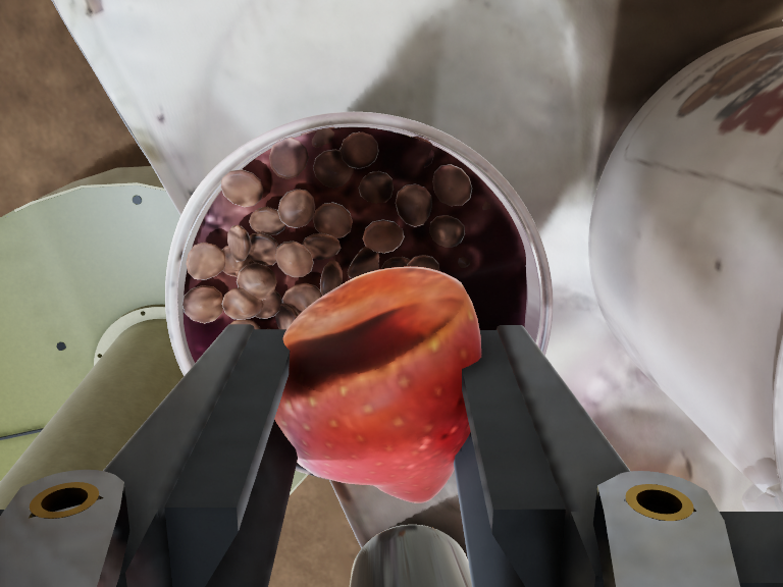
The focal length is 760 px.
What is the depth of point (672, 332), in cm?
24.3
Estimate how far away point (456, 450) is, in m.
0.124
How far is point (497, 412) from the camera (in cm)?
10.0
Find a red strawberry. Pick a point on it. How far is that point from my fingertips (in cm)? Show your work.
Where the fingertips would meet: at (375, 390), depth ≈ 13.2 cm
Red strawberry: at (376, 426), depth ≈ 11.3 cm
Forward = object depth - fingertip depth = 11.3 - 13.2 = -1.9 cm
Right of the fingertips ≈ 0.1 cm
Down from the fingertips ≈ 0.3 cm
Straight-line distance = √(forward² + right² + down²) = √((-1.9)² + 0.1² + 0.3²) = 1.9 cm
